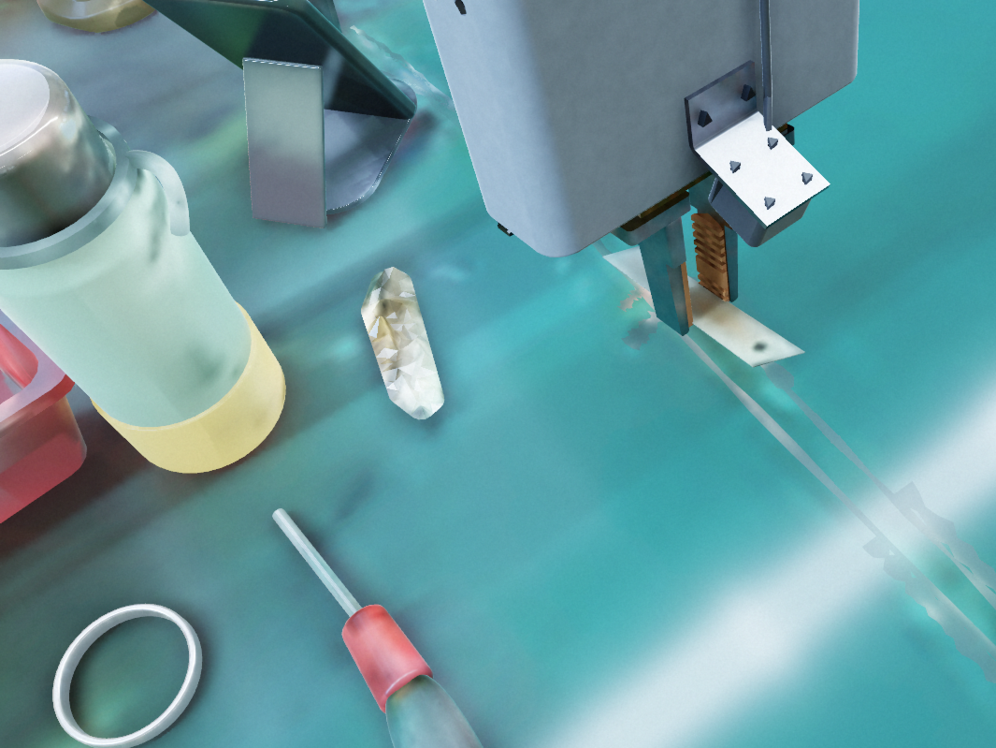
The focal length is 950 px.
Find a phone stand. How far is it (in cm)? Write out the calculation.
Pixel: (292, 166)
Endpoints: (247, 138), (393, 155)
Span in pixels = √((393 − 247)² + (155 − 138)²) = 147 px
True span ≈ 7.6 cm
Depth = focal length × true span ÷ span in pixels = 950 × 7.6 ÷ 147 = 49.1 cm
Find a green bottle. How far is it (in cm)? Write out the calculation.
Pixel: (200, 384)
Endpoints: (70, 377), (202, 251)
Span in pixels = √((202 − 70)² + (377 − 251)²) = 182 px
True span ≈ 6.6 cm
Depth = focal length × true span ÷ span in pixels = 950 × 6.6 ÷ 182 = 34.5 cm
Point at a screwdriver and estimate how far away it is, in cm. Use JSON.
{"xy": [437, 736], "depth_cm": 32.4}
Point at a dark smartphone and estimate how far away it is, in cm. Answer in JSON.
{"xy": [233, 33], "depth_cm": 42.2}
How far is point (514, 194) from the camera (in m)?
0.28
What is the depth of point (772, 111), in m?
0.30
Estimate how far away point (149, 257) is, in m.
0.32
